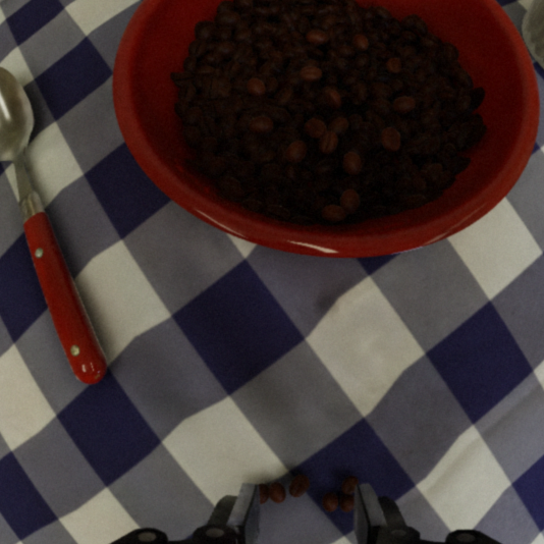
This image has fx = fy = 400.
Does the spoon at (0, 105) lie beyond 5 inches of the camera? Return a boolean. true
Please compute the straight-line distance between the spoon at (0, 105) and the spot at pixel (218, 15). Answer in inches. 5.4 inches
Which is closer to the camera if you compare the spot at pixel (392, 156) and the spot at pixel (124, 75)? the spot at pixel (124, 75)
For this image, determine the depth of the spot at pixel (14, 494). Answer in inches. 6.5 inches
Tell me the distance from the viewpoint to the spot at pixel (437, 492). Answer in inches. 6.1 inches
Does the spot at pixel (173, 68) lie beyond 3 inches of the camera? Return a boolean. true
